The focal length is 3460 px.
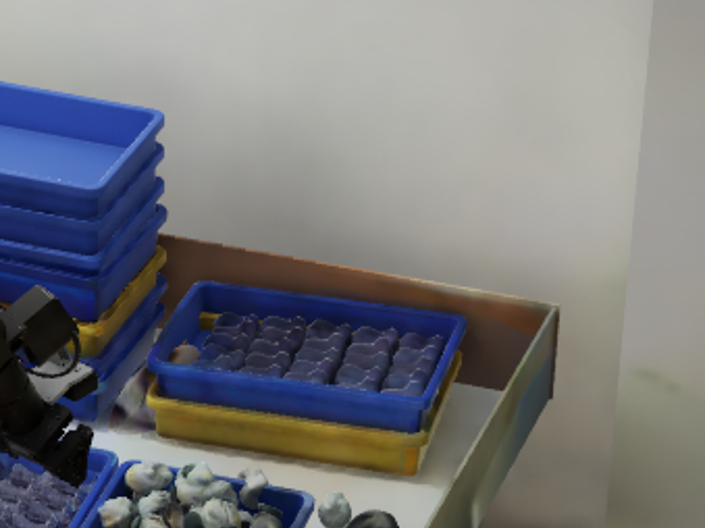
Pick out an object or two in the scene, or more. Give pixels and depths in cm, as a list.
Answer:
- stacked tray (63,134): 464.8 cm

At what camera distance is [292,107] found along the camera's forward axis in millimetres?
4739

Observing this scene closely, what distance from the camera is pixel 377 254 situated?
4802mm

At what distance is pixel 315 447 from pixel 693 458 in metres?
0.505

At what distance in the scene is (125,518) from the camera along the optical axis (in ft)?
13.926

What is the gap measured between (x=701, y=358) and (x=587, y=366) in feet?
1.023

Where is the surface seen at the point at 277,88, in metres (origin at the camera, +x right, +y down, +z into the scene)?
(-0.102, -0.240, 4.733)

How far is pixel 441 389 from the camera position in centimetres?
453.8

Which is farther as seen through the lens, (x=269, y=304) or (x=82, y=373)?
(x=269, y=304)

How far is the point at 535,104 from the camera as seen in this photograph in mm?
4621

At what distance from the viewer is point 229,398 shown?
14.766ft

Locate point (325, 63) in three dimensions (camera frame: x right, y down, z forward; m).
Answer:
(-0.037, -0.271, 4.692)

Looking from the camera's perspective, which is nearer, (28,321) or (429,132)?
(28,321)

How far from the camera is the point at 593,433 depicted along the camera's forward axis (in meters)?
4.822

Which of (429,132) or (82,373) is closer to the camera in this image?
(82,373)

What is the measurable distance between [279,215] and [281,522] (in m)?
0.628

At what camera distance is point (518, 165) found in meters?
4.669

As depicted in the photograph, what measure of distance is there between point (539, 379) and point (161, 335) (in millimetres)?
503
